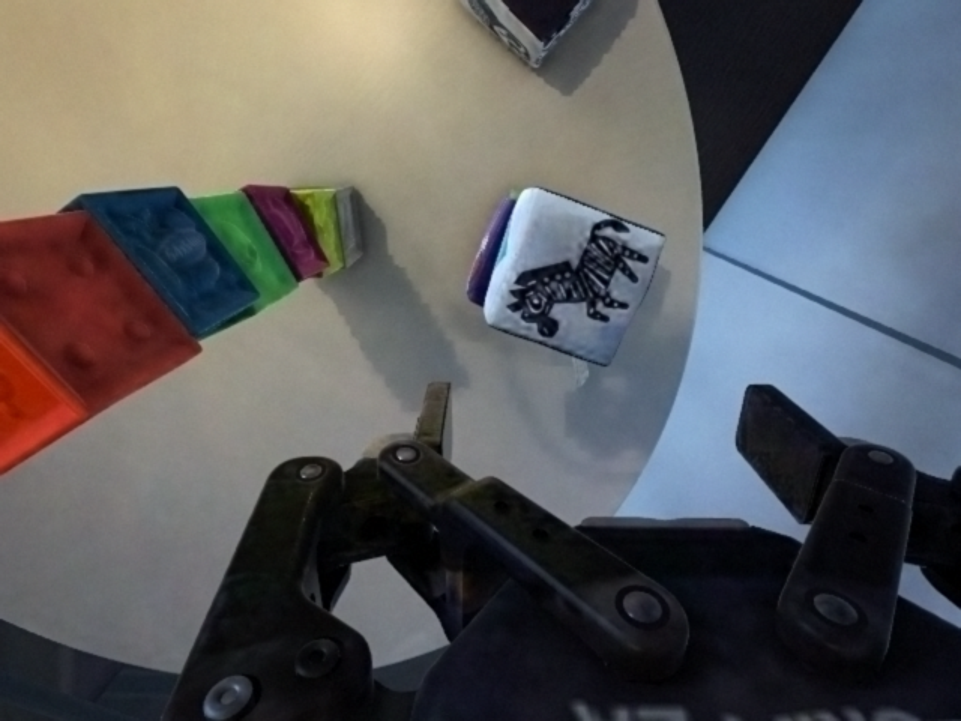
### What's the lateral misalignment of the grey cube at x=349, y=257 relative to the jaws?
13.7 centimeters to the left

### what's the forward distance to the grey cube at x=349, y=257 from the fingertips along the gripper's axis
25.0 centimeters

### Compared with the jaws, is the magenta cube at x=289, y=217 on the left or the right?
left

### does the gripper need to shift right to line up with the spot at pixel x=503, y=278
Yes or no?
no

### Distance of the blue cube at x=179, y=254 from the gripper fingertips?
15.6 centimeters

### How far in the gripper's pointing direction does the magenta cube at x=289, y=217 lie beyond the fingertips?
16.0 centimeters

